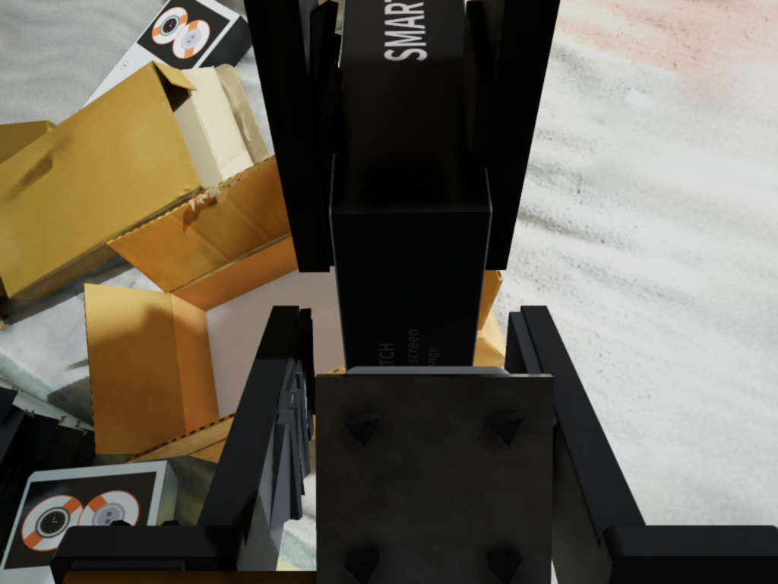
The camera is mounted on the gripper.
<question>how much do i slide the jaws over and up or down so they're lined up on the point at 234,370
Tell me briefly.</question>
<answer>11.2 centimetres to the left and 18.4 centimetres down to line up with the point at 234,370.</answer>
<question>Sideways move to line up with the point at 33,416, please. Tell me briefly.</question>
<answer>Roughly 24.0 centimetres to the left for the point at 33,416.</answer>
<question>Which way is the point at 255,244 from the fingertips, left or right, and how far? Tell me briefly.</question>
<answer>Roughly 9.4 centimetres to the left for the point at 255,244.</answer>
<question>How far ahead of your fingertips is the point at 33,416, counting only the way the gripper faces? Tell me briefly.</question>
<answer>23.9 centimetres.</answer>
